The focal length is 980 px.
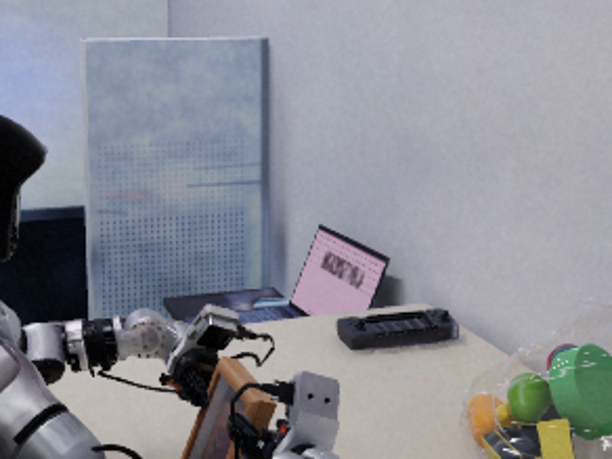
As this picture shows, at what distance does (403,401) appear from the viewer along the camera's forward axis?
1.57 m

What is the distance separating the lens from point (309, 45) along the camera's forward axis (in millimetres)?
2599

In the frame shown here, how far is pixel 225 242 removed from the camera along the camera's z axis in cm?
297.3

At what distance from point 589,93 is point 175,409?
0.80 meters

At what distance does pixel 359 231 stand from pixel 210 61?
78.2 cm

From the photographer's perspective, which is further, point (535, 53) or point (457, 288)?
point (457, 288)

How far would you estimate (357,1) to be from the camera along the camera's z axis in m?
2.28

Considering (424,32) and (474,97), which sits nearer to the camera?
(474,97)

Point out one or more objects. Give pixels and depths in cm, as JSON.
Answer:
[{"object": "dark handheld controller", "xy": [359, 328], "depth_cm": 179.1}]

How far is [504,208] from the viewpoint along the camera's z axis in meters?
1.76

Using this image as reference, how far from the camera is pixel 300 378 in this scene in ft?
3.22

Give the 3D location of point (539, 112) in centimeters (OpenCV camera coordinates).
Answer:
(38.7, -19.5, 163.5)

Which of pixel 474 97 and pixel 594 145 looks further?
pixel 474 97

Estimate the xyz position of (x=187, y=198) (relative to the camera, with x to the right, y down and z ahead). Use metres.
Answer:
(-0.352, -0.094, 2.899)

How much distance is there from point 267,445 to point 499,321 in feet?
2.97

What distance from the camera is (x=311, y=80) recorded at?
8.545 feet

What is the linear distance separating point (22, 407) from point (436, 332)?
1.10 m

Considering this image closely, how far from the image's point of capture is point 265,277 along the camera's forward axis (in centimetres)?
304.5
